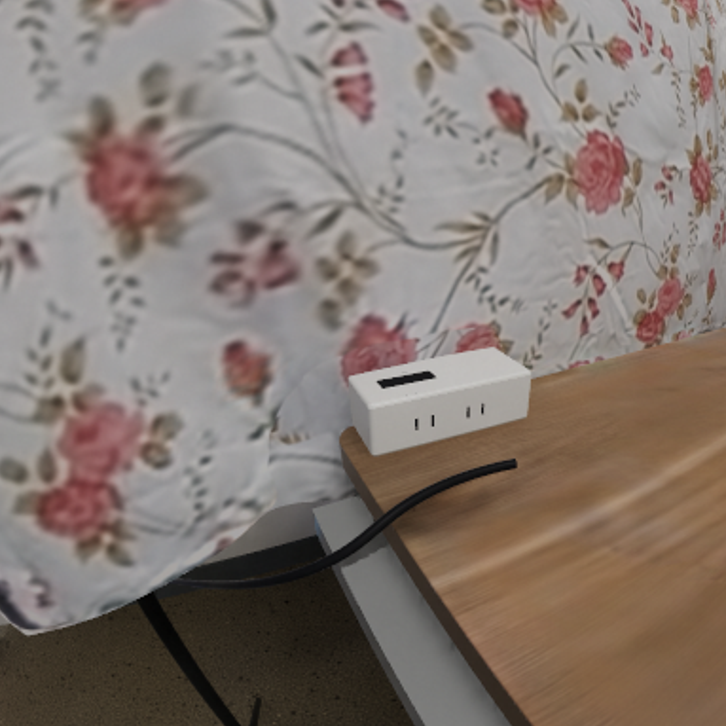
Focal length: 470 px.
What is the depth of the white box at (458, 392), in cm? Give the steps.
Actual span ≈ 13.4 cm
Opposite edges: (352, 419), (530, 374)
Apparent span = √((530 - 352)² + (419 - 374)²) = 184 px
Distance = focal length · actual span / apparent span = 470 · 13.4 / 184 = 34.2 cm
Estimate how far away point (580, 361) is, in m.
0.457
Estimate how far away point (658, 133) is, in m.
0.395
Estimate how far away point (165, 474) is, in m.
0.278
